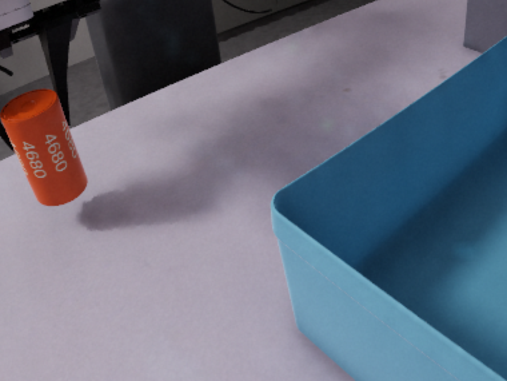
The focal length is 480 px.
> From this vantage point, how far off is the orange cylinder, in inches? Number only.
12.7
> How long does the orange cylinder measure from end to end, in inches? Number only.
3.6
